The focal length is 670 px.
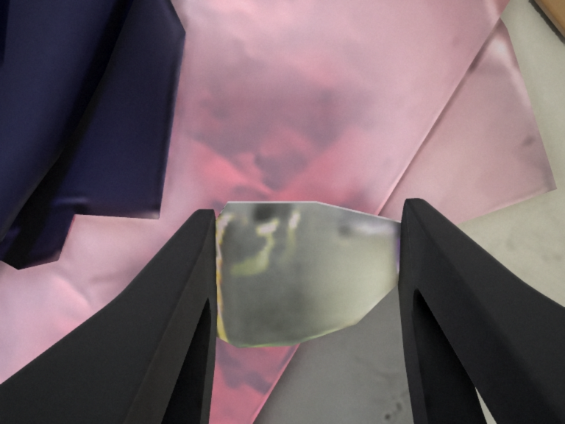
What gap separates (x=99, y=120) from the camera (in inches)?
6.22

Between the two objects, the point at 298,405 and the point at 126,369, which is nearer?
the point at 126,369

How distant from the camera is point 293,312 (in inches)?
4.42

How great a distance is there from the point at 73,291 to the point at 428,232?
112 mm

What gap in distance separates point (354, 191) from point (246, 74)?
3.9cm

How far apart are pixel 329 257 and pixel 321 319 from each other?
0.036 ft

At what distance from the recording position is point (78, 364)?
6.3 cm

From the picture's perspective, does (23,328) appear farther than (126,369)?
Yes

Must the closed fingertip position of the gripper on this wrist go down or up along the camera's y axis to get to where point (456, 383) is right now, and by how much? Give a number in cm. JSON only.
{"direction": "down", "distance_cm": 2.1}

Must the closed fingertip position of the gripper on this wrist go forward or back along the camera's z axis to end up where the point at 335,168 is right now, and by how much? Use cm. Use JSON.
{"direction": "forward", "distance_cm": 5.4}

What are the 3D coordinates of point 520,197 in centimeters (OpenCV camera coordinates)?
(6.1, -0.4, 17.1)

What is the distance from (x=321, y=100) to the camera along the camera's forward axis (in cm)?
16.2

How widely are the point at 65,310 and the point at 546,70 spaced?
0.135m

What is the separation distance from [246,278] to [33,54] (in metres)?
0.070

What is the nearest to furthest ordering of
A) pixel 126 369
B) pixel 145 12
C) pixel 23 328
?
1. pixel 126 369
2. pixel 145 12
3. pixel 23 328

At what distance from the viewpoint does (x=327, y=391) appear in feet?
0.622

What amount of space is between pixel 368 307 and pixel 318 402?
0.087 m

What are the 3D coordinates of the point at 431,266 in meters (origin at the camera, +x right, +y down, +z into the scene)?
(0.020, 0.007, 0.088)

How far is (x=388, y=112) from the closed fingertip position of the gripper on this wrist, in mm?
61

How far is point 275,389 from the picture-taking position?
18.9 cm

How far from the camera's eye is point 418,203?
0.335 feet

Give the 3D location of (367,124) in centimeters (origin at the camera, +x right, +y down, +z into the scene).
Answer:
(2.1, -2.1, 16.3)

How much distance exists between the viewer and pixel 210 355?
104 mm

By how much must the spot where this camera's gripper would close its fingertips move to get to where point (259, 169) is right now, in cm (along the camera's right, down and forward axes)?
(-1.0, -1.4, 5.4)

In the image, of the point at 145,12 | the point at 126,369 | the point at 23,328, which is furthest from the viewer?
the point at 23,328

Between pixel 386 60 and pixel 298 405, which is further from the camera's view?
pixel 298 405

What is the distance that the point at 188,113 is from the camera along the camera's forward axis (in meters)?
0.162
